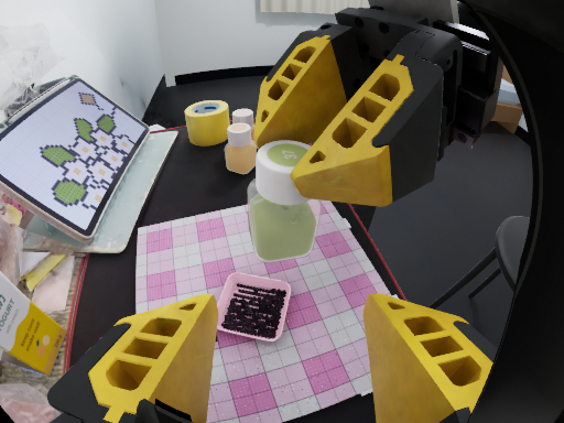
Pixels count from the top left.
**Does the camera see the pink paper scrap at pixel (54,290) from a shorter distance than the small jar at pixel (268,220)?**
No

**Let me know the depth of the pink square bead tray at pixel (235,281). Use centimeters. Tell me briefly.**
Close to 22.0 centimeters.

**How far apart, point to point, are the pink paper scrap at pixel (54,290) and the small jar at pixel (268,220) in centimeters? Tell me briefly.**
About 25.4 centimeters apart.

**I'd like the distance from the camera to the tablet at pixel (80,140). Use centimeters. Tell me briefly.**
It's roughly 28.1 centimeters from the lens.

